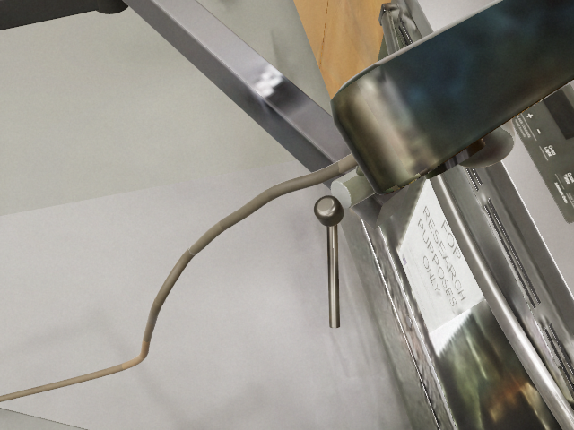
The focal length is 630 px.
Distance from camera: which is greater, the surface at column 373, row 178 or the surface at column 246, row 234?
the surface at column 246, row 234
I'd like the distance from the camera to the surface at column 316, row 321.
about 1.5 m
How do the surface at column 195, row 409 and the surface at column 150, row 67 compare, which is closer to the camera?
the surface at column 195, row 409
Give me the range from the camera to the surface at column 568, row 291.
about 0.6 m
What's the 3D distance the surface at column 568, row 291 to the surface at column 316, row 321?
about 1.0 m
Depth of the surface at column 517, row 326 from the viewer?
about 0.7 m
